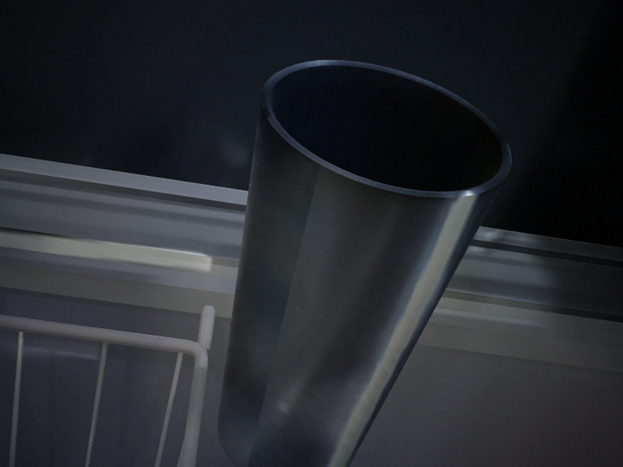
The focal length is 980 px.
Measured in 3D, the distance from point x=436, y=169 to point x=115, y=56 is two hundred twenty millimetres.
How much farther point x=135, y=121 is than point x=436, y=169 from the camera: one hundred seventy millimetres.
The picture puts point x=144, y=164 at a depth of five hundred twenty-eight millimetres.
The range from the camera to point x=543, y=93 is five hundred fourteen millimetres.
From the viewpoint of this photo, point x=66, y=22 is four hundred eighty-eight millimetres away.
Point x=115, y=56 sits four hundred ninety-seven millimetres from the camera.
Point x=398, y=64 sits five hundred four millimetres from the camera.
